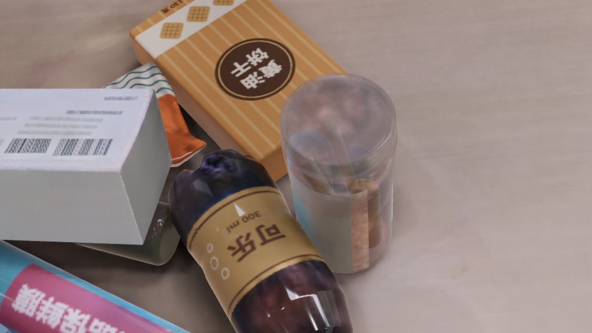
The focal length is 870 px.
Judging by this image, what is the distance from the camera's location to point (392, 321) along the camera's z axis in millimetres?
468

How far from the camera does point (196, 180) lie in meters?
0.458

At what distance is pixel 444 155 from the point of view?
52.4cm

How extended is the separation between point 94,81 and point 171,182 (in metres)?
0.102

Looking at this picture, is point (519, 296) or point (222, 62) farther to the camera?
point (222, 62)

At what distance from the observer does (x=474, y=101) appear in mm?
544

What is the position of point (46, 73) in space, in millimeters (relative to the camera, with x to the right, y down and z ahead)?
(-169, -63, 587)

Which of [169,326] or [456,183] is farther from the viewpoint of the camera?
[456,183]

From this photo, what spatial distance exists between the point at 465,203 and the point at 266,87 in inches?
5.40

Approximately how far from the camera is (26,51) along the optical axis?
0.600 meters

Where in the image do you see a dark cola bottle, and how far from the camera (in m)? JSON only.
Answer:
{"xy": [251, 239], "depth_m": 0.436}

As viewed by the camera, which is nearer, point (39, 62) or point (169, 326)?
point (169, 326)

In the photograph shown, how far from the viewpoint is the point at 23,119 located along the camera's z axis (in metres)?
0.445

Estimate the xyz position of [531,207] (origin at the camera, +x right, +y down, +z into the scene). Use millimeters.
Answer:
(136, 24, 499)

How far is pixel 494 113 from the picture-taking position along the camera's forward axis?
0.538 m

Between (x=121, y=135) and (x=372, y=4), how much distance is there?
0.781 feet

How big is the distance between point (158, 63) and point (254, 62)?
62 millimetres

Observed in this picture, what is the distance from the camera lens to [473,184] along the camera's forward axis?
1.677 ft
